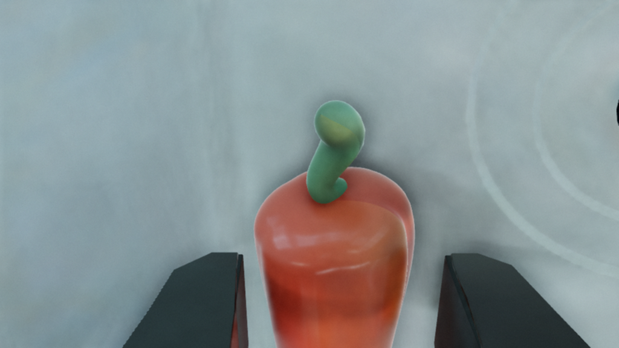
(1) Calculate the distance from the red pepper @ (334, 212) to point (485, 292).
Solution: Roughly 0.026 m
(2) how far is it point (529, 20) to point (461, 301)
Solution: Roughly 0.045 m
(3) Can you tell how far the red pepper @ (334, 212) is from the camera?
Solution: Roughly 0.099 m
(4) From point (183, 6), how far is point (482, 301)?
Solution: Roughly 0.070 m
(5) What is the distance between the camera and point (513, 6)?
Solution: Roughly 0.095 m
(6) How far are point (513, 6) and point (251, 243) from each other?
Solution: Roughly 0.072 m
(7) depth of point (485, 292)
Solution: Roughly 0.095 m
